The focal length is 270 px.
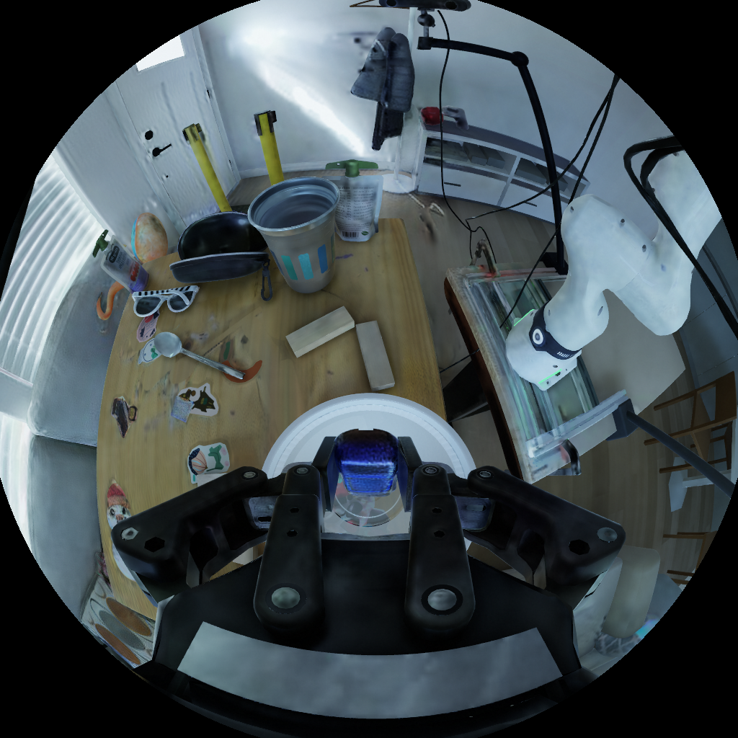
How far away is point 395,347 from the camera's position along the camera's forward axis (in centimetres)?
30.0

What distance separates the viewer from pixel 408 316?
0.315 metres

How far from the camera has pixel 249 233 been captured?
0.334m

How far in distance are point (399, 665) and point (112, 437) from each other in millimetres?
442

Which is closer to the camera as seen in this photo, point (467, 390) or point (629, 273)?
point (629, 273)

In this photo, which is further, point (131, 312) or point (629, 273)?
point (131, 312)

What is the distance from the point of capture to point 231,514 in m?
0.076

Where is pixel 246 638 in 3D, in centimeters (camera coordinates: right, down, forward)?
(-1.9, 4.3, 2.3)

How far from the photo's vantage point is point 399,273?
1.109 ft

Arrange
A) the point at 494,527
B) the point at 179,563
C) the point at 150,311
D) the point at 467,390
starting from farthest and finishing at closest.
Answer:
the point at 467,390
the point at 150,311
the point at 494,527
the point at 179,563

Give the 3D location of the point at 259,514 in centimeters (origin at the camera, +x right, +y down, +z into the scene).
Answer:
(-3.8, 5.0, 7.7)

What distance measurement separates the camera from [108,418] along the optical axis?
0.255 m

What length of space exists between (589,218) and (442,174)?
1.555 feet

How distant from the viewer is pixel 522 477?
0.528m

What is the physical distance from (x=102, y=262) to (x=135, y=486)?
0.331m

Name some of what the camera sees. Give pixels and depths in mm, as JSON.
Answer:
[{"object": "black case", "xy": [213, 246], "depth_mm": 336}, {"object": "barrier post", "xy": [189, 136], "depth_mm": 722}, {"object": "cup", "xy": [310, 214], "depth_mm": 281}]

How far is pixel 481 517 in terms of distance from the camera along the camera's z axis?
76 mm

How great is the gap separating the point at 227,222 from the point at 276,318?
18.6cm
